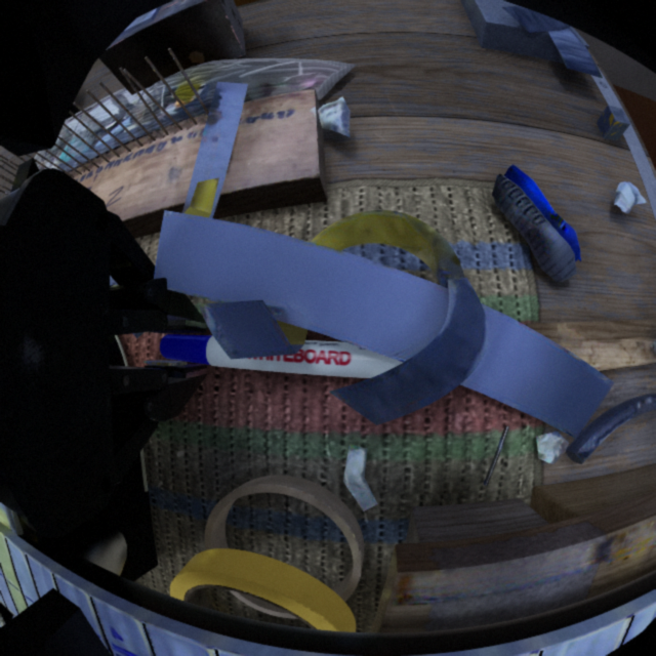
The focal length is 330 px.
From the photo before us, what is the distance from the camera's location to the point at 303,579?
0.376 feet

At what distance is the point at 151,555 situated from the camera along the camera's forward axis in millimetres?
142

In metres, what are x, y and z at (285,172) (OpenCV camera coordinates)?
(-0.021, -0.077, 0.151)

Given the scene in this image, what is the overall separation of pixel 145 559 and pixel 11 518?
0.092m

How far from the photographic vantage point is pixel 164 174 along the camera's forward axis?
0.546ft

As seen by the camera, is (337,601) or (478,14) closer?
(337,601)

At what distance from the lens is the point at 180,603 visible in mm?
64

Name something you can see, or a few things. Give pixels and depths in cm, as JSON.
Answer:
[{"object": "wooden fret wire holder board", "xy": [135, 166], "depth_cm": 17.3}, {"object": "yellow masking tape roll", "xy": [321, 605], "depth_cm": 10.5}]

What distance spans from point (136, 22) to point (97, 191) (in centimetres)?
14.6

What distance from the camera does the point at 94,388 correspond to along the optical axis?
0.228 ft

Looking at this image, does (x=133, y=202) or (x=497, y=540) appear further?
(x=133, y=202)

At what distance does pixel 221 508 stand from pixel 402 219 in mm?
151

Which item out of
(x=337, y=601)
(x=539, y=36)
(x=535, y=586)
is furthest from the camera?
(x=539, y=36)

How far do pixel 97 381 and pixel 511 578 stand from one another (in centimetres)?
12.3

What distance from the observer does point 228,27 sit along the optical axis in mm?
166

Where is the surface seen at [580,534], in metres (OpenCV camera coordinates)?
(0.075, 0.061, 0.064)

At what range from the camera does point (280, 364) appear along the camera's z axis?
0.146 m

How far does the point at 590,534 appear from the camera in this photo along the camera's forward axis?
0.062m
